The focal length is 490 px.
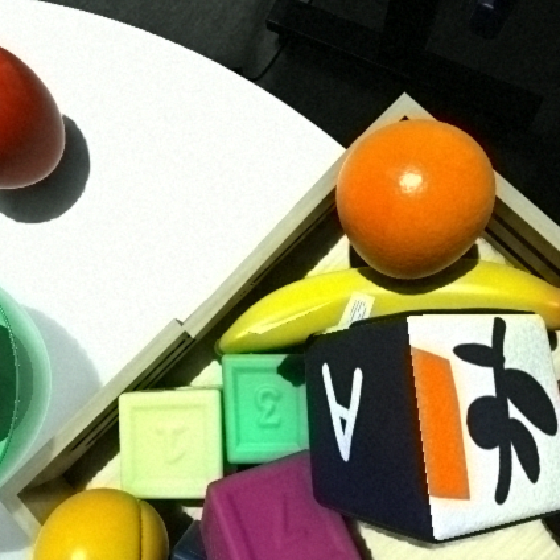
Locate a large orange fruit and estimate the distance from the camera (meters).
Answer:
(404, 185), 0.207 meters

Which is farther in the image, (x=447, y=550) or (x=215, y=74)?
(x=215, y=74)

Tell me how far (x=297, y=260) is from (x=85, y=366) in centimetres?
15.0

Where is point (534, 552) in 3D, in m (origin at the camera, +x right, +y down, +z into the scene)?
(0.139, 0.150, 0.263)

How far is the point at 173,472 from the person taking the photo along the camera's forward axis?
0.23 metres

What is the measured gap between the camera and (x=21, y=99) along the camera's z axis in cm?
26.4

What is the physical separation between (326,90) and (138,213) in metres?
0.91

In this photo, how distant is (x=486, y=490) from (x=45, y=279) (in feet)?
0.91

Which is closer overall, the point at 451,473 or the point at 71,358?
the point at 451,473

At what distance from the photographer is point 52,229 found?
317 millimetres

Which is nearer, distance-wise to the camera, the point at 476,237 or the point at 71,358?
the point at 476,237

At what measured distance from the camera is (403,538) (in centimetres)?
26.8

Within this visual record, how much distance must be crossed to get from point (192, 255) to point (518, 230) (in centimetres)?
18.5

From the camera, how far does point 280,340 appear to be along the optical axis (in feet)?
0.84

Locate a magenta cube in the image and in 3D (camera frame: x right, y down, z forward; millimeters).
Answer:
(279, 551), at (0, 111, 190)

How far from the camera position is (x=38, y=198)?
1.054 feet

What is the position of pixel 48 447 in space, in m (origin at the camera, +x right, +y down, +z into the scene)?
(-0.122, 0.088, 0.242)

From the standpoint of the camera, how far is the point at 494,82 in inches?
39.46

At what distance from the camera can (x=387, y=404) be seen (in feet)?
0.56
